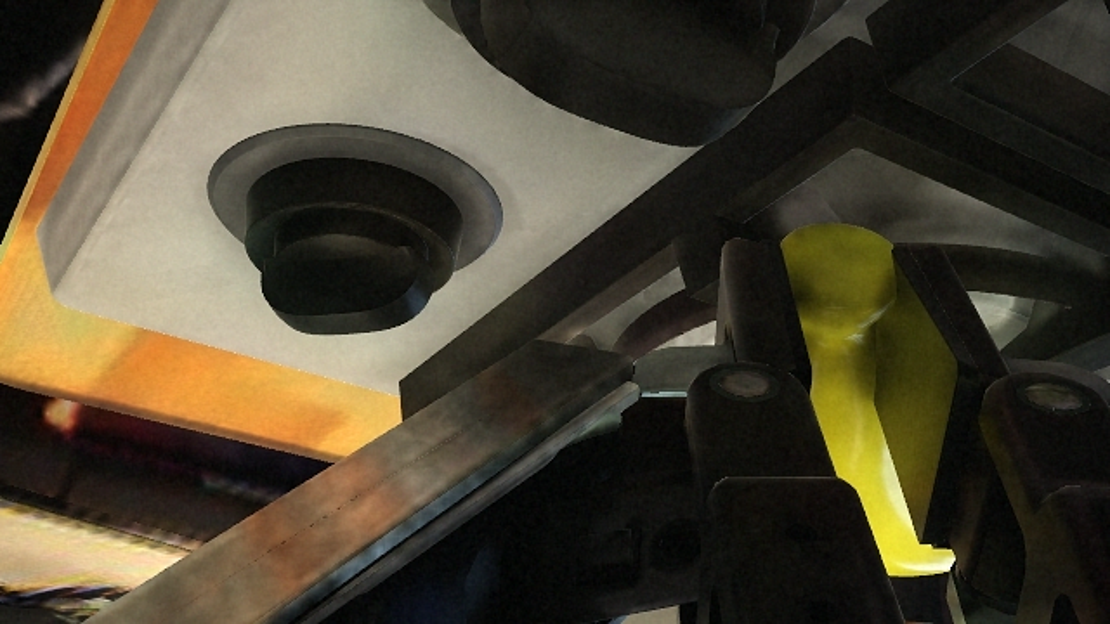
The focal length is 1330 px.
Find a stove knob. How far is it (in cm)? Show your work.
Pixel: (337, 243)
Opposite edges: (244, 246), (459, 246)
Apparent span = 459 - 244 = 215 px
Actual span ≈ 3.5 cm
Depth = focal length · actual span / apparent span = 1330 · 3.5 / 215 = 21.7 cm
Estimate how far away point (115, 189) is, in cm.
21.7
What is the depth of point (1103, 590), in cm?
9.5
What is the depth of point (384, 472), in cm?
10.6
